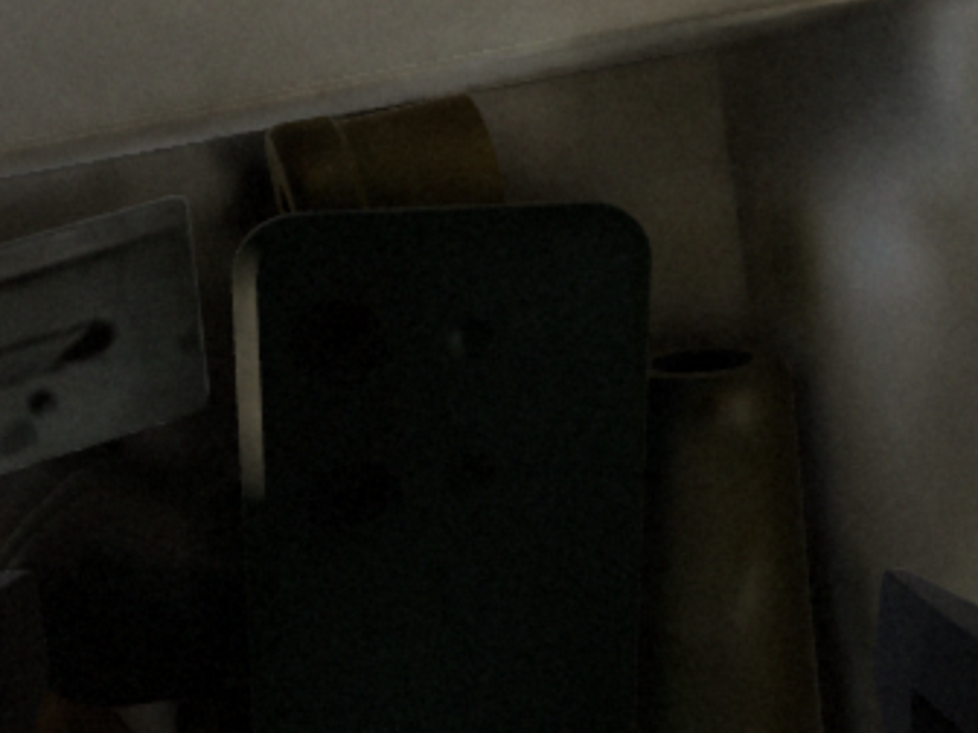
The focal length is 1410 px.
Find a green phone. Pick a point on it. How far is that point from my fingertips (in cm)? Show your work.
Where the fingertips would meet: at (460, 620), depth ≈ 15.9 cm
Green phone: at (423, 461), depth ≈ 28.4 cm
Forward = object depth - fingertip depth = 28.4 - 15.9 = 12.5 cm
Right of the fingertips ≈ -1.3 cm
Down from the fingertips ≈ -0.2 cm
Distance = √(forward² + right² + down²) = √(12.5² + (-1.3)² + (-0.2)²) = 12.6 cm
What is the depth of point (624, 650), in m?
0.306
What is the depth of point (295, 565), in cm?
28.5
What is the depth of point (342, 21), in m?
0.181
